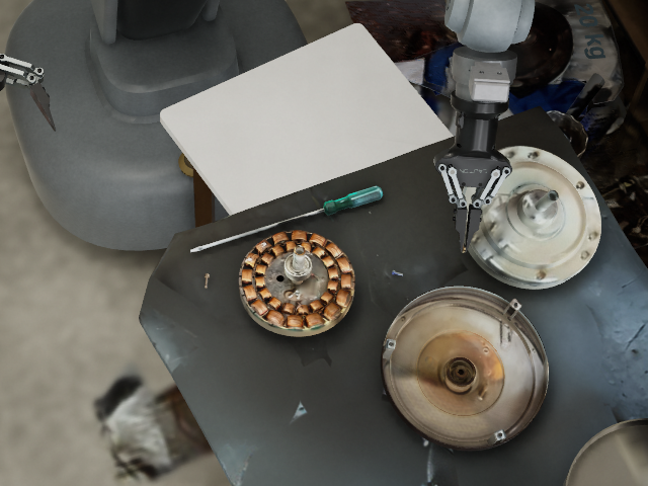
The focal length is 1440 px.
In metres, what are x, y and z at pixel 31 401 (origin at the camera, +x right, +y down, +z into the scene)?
(-0.515, 0.280, 2.547)

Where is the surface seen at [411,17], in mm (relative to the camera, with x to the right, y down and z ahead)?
(171, -441, 2824)

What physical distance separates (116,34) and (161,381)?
2.035 feet

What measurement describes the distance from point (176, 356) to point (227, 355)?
0.205ft

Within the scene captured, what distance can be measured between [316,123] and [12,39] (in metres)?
0.729

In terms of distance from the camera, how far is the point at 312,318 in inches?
69.75

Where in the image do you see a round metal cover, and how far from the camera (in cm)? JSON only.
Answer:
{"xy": [467, 343], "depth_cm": 179.9}

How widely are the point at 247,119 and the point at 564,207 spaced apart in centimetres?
59.8

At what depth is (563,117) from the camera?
255.3 cm

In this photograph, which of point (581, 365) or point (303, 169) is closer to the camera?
point (581, 365)

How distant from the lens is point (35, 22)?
266.4 cm

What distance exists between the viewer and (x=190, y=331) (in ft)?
5.935

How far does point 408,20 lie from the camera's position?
110.99 inches

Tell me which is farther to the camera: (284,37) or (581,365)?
(284,37)

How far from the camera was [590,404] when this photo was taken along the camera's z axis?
1.782 meters

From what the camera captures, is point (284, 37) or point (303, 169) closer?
point (303, 169)

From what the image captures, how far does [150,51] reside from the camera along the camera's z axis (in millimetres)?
2535

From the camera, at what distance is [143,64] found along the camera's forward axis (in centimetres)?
251.9

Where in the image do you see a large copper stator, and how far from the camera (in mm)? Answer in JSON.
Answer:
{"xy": [303, 300], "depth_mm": 1793}

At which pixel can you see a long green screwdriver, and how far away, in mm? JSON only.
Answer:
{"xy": [378, 193], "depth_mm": 1914}
